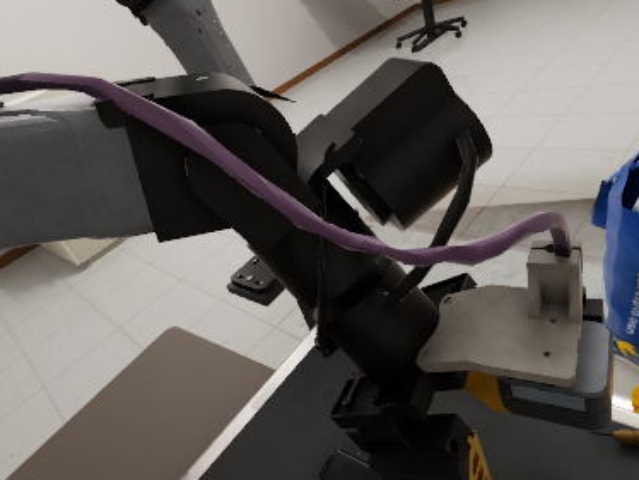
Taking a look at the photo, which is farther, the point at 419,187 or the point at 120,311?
the point at 120,311

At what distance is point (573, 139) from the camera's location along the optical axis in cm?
183.4

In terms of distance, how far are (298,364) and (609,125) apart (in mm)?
1938

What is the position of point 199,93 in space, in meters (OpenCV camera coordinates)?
(-0.044, -0.054, 0.157)

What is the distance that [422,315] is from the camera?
0.754ft

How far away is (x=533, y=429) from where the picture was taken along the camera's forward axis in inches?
12.60

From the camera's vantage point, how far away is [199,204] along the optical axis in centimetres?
17.5

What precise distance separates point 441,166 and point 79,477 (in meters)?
0.704

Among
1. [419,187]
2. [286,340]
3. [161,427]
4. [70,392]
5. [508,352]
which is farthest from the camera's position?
[70,392]

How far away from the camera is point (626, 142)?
66.84 inches

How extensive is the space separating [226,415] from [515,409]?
1.742ft

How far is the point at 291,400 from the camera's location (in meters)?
0.402

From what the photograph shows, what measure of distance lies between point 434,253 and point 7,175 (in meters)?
0.153

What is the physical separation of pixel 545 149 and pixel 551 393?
190.2 cm

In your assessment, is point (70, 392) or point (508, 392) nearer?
point (508, 392)

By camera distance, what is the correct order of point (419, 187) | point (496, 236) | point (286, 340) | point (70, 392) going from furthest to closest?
point (70, 392), point (286, 340), point (419, 187), point (496, 236)

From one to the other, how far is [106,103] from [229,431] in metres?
0.337

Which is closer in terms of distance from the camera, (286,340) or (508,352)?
(508,352)

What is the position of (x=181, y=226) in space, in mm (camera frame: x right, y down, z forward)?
(-57, -6, 176)

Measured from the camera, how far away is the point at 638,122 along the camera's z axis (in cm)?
179.2

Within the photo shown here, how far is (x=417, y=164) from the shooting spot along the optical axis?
0.207 m

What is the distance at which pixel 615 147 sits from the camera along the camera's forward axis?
1.690 metres

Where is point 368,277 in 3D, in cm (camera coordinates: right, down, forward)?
(2.5, 2.0, 22.9)
